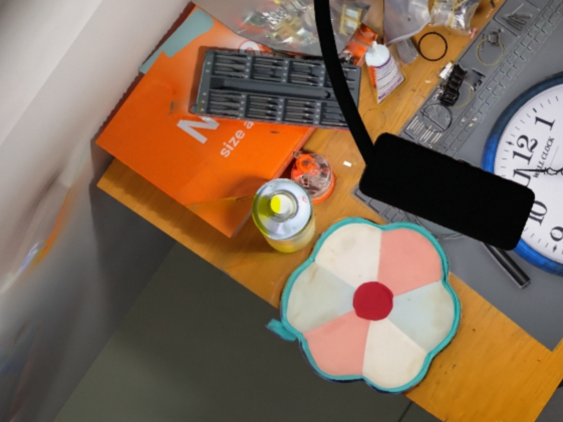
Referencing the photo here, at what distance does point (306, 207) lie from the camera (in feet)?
4.262

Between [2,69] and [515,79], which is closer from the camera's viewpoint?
[2,69]

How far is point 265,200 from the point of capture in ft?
4.249

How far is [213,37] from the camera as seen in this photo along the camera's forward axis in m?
1.429

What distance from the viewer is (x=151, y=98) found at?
1425 mm

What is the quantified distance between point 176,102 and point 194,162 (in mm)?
75

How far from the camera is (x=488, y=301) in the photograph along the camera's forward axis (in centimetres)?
149.0

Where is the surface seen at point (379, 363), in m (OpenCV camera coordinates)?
(0.120, 0.186, 1.478)

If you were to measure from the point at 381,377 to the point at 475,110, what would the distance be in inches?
13.87

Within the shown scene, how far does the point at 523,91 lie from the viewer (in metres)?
1.484

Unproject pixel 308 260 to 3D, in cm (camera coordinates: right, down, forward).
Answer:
(3.3, 6.0, 148.6)

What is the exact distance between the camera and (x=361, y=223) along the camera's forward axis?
1.490 meters

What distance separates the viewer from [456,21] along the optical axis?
1.497 metres

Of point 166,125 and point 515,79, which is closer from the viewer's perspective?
point 166,125

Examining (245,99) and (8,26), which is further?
(245,99)

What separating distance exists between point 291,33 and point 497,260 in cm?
37.5

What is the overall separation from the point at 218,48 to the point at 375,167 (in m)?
0.547

